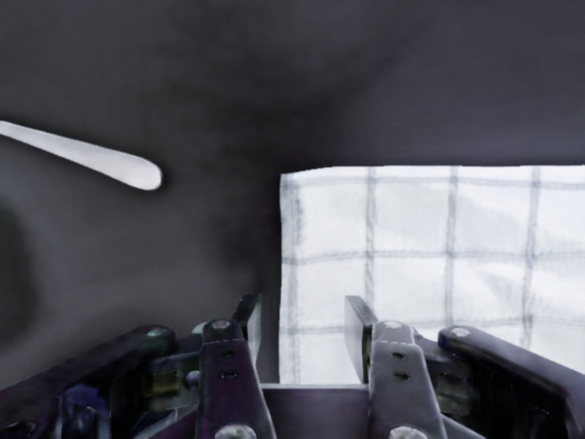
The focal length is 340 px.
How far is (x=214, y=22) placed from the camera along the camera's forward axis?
0.508 ft

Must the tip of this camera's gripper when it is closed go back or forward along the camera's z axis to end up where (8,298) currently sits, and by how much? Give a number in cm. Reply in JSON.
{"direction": "forward", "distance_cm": 1.8}

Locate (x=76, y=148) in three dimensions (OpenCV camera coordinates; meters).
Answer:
(-0.099, -0.032, 0.156)

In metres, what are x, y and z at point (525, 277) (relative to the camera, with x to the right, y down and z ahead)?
(0.112, 0.028, 0.165)

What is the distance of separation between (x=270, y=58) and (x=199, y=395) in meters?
0.14

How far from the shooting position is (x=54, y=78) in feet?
0.52

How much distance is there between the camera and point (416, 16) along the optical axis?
0.511 ft

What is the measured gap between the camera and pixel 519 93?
0.527 ft

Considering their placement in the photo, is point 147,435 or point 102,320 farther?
point 102,320

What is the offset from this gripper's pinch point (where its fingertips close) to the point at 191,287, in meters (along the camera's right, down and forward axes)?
(-0.055, -0.009, 0.019)

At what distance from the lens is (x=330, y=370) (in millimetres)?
170

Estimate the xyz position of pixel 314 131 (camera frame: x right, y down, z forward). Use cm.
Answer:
(1.1, -4.2, 16.2)

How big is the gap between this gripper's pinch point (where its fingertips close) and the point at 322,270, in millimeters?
24

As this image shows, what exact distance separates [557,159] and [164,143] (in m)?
0.19

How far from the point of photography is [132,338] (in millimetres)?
95

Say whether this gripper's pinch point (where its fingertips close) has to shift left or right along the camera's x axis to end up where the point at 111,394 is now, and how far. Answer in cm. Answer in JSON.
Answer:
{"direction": "left", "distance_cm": 5.1}

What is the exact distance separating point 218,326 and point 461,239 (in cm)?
12.2

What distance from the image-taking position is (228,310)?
173mm

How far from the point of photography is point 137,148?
0.16m

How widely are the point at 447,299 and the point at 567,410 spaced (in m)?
0.10

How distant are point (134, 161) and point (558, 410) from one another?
0.554ft

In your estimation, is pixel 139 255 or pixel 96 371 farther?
pixel 139 255

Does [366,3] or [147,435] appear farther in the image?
[366,3]

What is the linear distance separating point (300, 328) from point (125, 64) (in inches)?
5.85

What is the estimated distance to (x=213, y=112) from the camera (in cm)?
16.0
